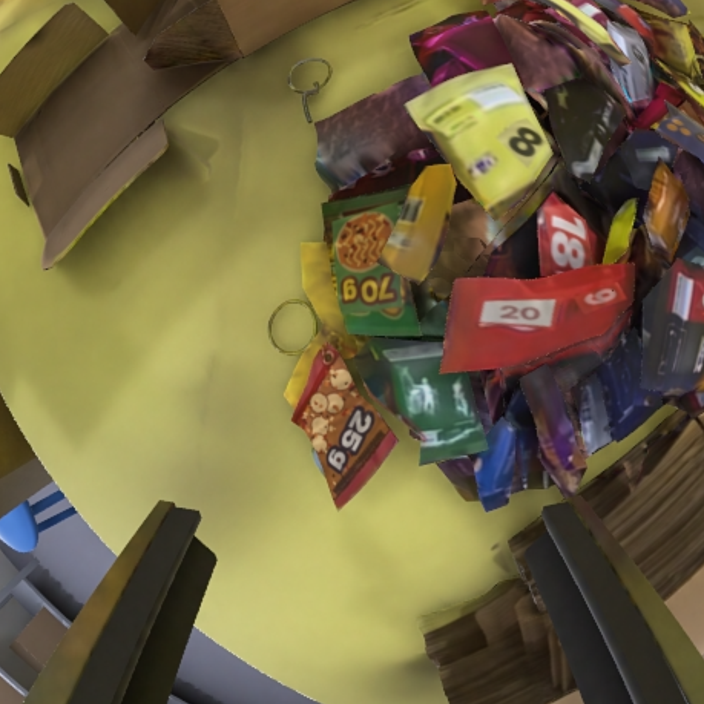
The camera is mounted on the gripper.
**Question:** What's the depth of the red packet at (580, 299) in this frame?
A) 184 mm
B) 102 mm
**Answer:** B

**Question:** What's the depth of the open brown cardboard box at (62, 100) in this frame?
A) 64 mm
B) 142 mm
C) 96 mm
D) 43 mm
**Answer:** B

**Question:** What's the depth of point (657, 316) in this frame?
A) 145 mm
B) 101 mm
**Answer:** B

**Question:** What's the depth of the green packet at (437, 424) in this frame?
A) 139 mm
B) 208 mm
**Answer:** A

